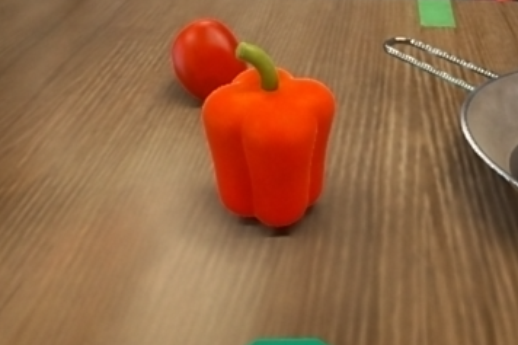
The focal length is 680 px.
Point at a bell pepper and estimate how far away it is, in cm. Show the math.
Location: (255, 175)
Edges: (227, 209), (302, 78)
Span in the image = sqrt((302 - 227)^2 + (209 - 78)^2) = 151 px
Physical span ≈ 6.0 cm
Depth = focal length * physical span / span in the image = 680 * 6.0 / 151 = 27.0 cm
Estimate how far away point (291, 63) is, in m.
0.416
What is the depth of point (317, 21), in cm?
48.1
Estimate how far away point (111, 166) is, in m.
0.315
